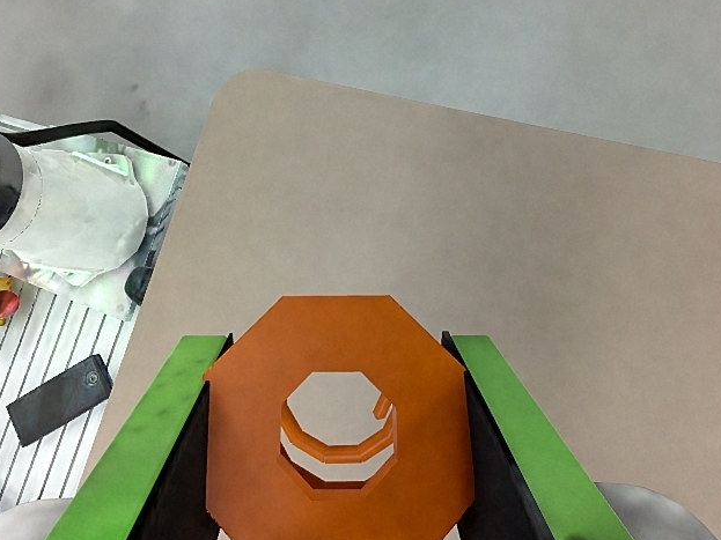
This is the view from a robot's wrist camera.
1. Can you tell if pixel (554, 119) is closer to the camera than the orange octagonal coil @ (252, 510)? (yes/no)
no
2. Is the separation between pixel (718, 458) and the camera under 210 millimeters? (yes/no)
no
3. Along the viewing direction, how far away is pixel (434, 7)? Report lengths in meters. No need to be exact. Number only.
1.30
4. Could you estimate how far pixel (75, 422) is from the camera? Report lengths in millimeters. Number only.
549
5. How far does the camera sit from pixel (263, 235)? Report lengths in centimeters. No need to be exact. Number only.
38
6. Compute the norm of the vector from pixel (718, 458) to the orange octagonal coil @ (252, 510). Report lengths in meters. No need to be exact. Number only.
0.38
